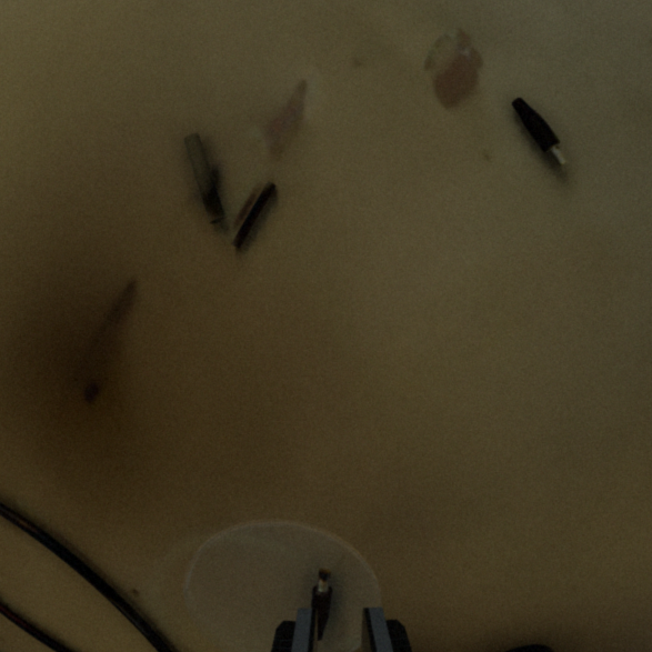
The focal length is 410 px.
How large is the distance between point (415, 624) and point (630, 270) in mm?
210

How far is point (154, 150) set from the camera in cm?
16.2

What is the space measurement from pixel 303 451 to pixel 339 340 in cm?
4.8

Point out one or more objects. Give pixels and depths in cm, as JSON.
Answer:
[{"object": "black cable", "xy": [138, 620], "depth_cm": 15.4}, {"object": "barrel plug", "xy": [321, 595], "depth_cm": 15.0}]

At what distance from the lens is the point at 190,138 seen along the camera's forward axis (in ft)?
0.513

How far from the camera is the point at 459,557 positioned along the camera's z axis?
16.2 cm

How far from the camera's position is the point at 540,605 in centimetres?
16.3

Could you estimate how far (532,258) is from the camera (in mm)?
164

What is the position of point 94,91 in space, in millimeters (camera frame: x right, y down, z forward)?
(-118, -122, 162)

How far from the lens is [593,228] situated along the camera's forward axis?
164mm

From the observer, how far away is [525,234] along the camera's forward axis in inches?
6.45

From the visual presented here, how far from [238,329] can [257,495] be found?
0.235 feet

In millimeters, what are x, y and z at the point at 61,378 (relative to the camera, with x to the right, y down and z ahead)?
(-123, 22, 161)

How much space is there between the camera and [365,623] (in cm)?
11.1

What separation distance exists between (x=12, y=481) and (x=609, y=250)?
12.96 inches
